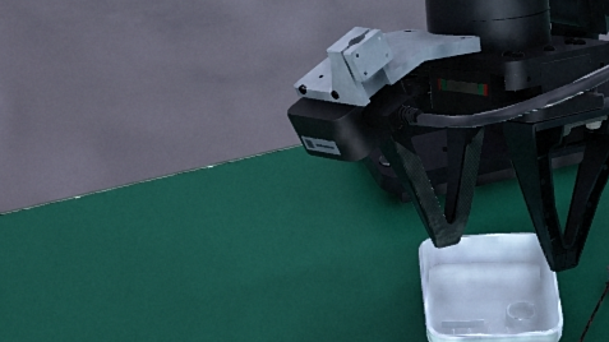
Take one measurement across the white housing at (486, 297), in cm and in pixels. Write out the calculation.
Real size ≈ 6.6 cm
Opposite edges: (423, 302), (559, 293)
Apparent size = sqrt((559 - 423)^2 + (302 - 293)^2) = 136 px
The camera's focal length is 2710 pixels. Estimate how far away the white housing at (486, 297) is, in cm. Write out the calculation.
Distance from the camera = focal length * real size / apparent size = 2710 * 6.6 / 136 = 131.5 cm
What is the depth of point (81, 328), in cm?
131.3
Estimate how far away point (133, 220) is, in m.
1.39
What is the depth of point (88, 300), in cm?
133.1
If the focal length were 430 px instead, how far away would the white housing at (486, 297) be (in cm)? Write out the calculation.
Distance from the camera = focal length * real size / apparent size = 430 * 6.6 / 136 = 20.9 cm
